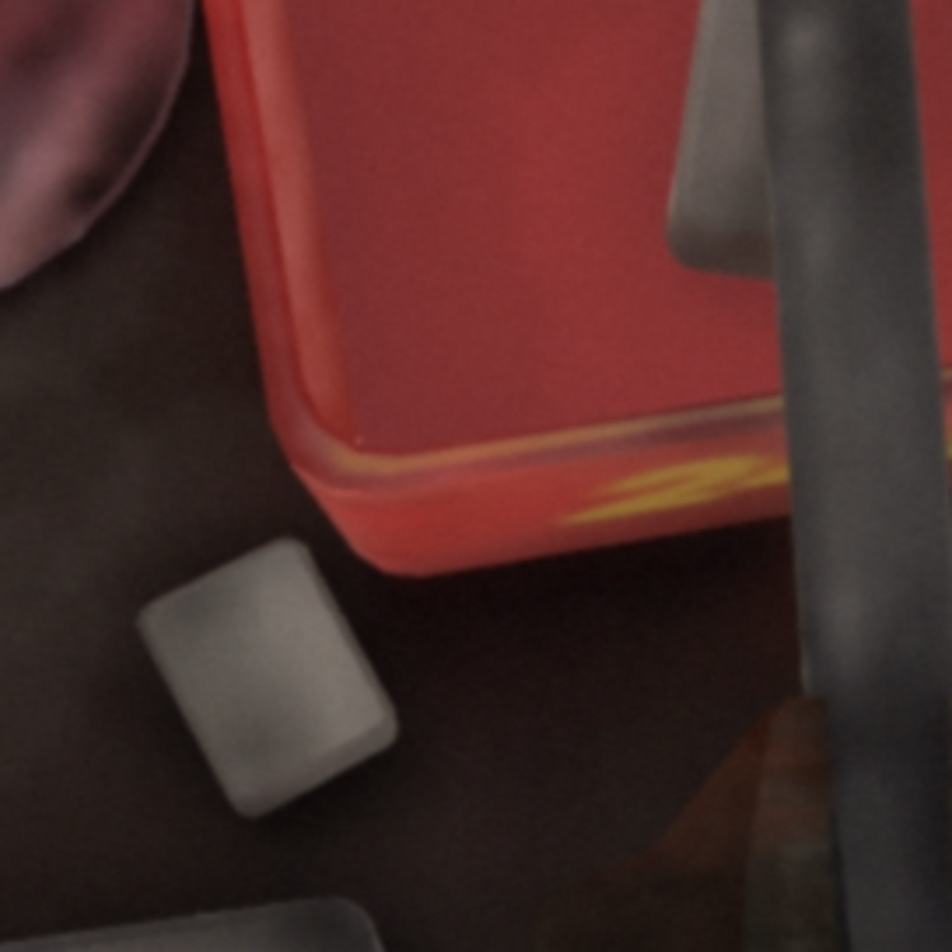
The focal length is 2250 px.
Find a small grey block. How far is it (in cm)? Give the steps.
Position in the image: (323, 708)
Opposite edges: (213, 572), (325, 779)
Size in the image = √((325 − 213)² + (779 − 572)²) = 235 px
True size ≈ 2.3 cm
Distance = focal length × true size / size in the image = 2250 × 2.3 / 235 = 22.0 cm
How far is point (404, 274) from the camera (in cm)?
23.2
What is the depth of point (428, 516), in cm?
18.9
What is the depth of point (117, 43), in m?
0.236
